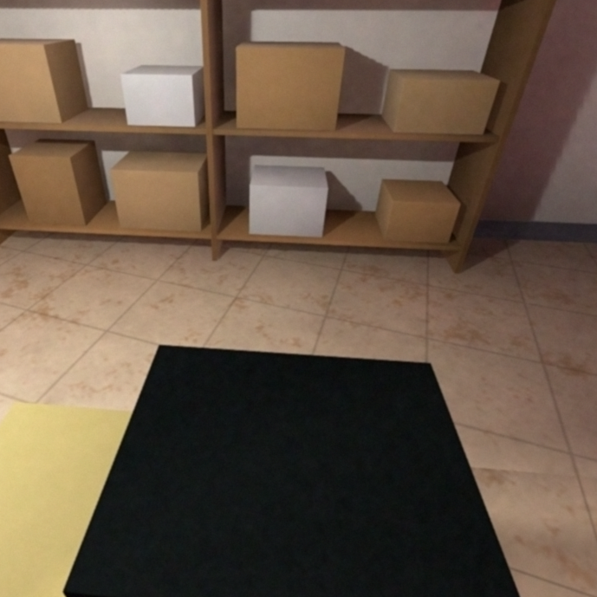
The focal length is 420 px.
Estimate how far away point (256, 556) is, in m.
0.43
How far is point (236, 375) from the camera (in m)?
0.64
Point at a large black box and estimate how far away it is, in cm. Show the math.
Position in the image: (326, 508)
Edges: (83, 539), (509, 567)
Apparent size = √((509 - 83)² + (567 - 539)²) = 427 px
Physical size ≈ 43.8 cm
Distance from the camera = focal length · physical size / apparent size = 420 · 43.8 / 427 = 43.1 cm
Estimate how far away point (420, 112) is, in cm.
169.5
